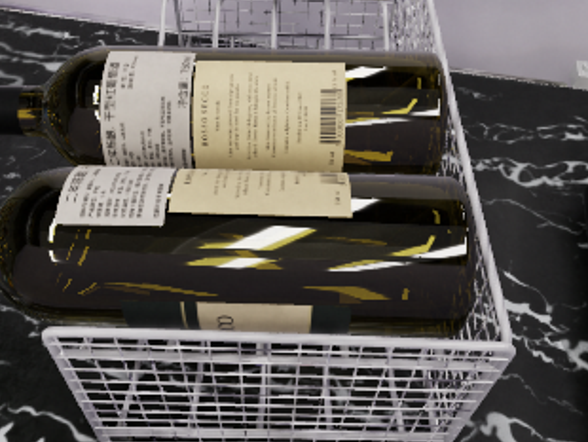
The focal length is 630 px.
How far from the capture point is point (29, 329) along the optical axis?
428mm

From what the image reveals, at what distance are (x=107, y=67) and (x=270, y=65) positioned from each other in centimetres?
8.4

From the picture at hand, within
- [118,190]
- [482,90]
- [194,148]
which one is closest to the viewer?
[118,190]

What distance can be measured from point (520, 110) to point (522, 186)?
9.1 cm

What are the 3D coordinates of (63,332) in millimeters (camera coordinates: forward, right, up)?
(265, -96, -46)

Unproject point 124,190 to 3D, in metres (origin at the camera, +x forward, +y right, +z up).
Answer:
(0.270, -0.073, 0.014)

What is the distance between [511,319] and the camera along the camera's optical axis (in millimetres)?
446

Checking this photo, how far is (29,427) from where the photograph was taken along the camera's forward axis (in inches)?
15.38

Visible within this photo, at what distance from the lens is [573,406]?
1.350 ft

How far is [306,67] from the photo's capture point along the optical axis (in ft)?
1.055

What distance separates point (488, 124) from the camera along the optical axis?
55.8cm

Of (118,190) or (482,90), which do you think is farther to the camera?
(482,90)

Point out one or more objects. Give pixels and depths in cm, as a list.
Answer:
- white wire wine rack (54,348): 27.6 cm

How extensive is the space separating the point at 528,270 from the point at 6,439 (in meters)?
0.368

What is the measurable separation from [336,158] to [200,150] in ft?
0.233

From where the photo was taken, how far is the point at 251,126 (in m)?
0.317

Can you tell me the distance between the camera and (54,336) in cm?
26.7
